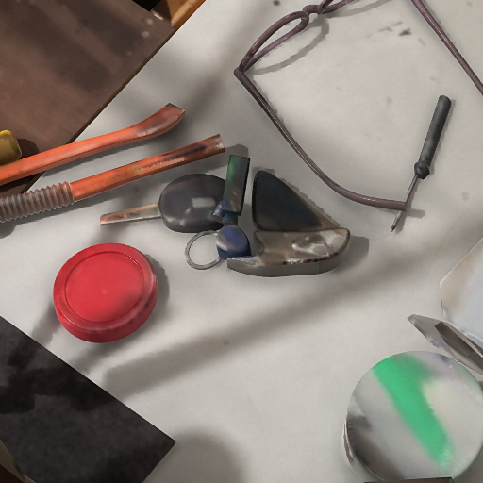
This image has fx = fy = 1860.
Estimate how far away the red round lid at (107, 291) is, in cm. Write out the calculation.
True size ≈ 6.8 cm
Edges: (54, 305), (157, 279)
Size in pixels = √((157 − 54)² + (305 − 279)²) = 106 px
Depth = focal length × true size ÷ size in pixels = 1860 × 6.8 ÷ 106 = 119.3 cm
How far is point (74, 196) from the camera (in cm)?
124.1
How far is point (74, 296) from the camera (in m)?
1.209
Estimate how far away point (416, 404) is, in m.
1.134
